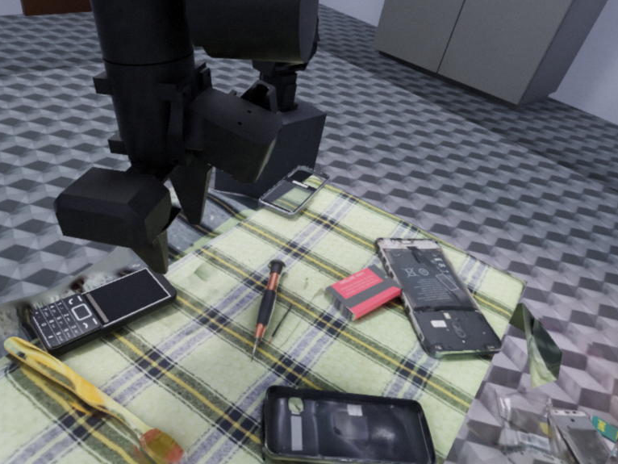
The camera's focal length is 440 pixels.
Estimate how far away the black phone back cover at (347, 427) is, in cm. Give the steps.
Actual size ≈ 12.7 cm
Opposite edges: (265, 421), (430, 434)
Size in the image = √((430 - 265)² + (434 - 421)²) = 166 px
Depth = focal length × actual size / size in the image = 440 × 12.7 / 166 = 33.7 cm
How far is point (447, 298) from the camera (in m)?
0.448
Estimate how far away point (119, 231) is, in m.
0.251
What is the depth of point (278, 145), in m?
0.771
